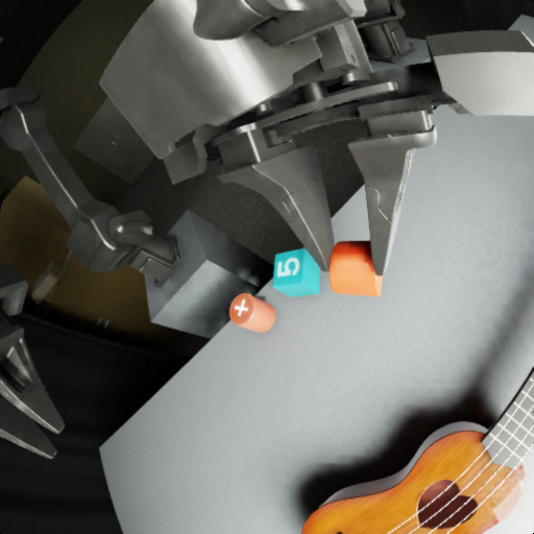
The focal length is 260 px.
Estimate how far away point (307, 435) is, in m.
0.172
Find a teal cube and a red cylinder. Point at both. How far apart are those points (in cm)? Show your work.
Teal cube: at (302, 268), depth ≈ 20.0 cm
Red cylinder: at (261, 315), depth ≈ 21.7 cm
Difference in the image plane ≈ 5.1 cm
Depth difference = 21.7 - 20.0 = 1.7 cm
Straight-line distance = √(difference in the image plane² + depth difference²) = √(5.1² + 1.7²) = 5.4 cm
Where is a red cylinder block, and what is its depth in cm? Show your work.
Position in the image: (347, 276)
Edge pixels: (355, 241), (355, 295)
Apparent size = 295 - 241 = 54 px
Physical size ≈ 3.1 cm
Distance from the camera = focal length × physical size / apparent size = 260 × 3.1 / 54 = 14.9 cm
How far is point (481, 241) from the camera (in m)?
0.147
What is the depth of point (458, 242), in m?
0.159
